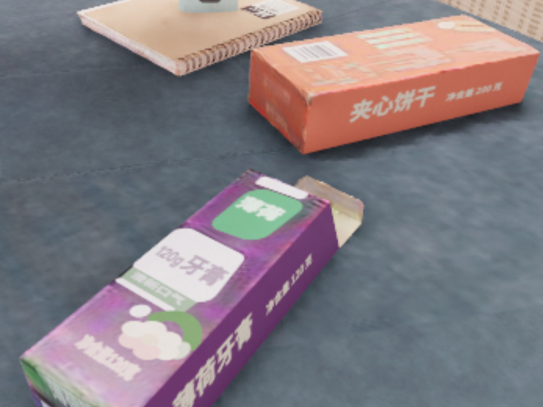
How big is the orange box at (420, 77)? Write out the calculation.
Real size ≈ 24.3 cm
Endpoints: (252, 105), (538, 58)
Apparent size = √((538 - 252)² + (105 - 58)²) = 290 px
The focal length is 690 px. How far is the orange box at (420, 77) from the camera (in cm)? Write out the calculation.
Distance = focal length · real size / apparent size = 690 · 24.3 / 290 = 57.8 cm
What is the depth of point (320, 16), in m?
0.74
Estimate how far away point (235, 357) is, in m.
0.34
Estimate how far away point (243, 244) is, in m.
0.37
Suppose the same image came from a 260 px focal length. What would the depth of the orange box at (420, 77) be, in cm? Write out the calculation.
Distance = focal length · real size / apparent size = 260 · 24.3 / 290 = 21.8 cm
